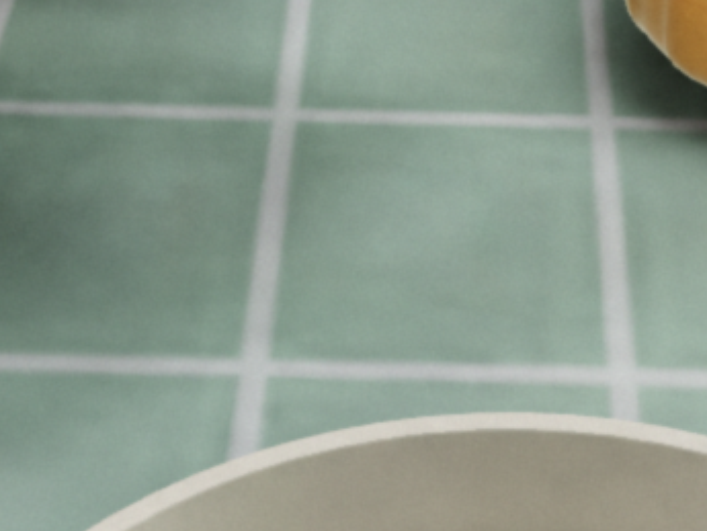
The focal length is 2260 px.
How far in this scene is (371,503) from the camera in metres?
0.163

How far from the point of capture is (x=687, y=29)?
265 millimetres

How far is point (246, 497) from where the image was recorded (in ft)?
0.522

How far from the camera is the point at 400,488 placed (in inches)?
6.41

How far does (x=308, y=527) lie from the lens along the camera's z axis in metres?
0.163

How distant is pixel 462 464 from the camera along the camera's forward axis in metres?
0.162

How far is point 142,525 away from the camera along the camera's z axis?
15.5cm

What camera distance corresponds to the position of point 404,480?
0.533ft
